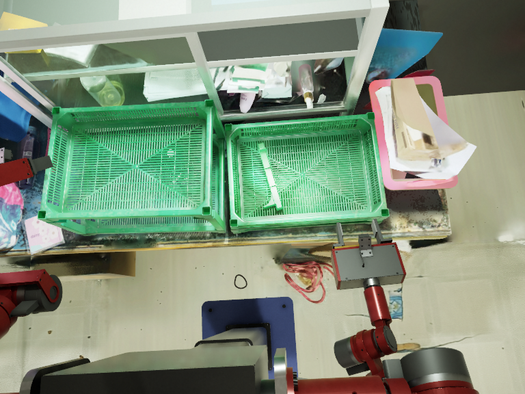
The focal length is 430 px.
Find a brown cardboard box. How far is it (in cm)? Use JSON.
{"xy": [411, 122], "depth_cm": 106.4}
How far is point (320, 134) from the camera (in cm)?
123.4
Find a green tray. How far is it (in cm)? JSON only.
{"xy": [206, 206], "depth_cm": 100.7}
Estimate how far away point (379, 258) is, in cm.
96.4
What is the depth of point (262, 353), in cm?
70.9
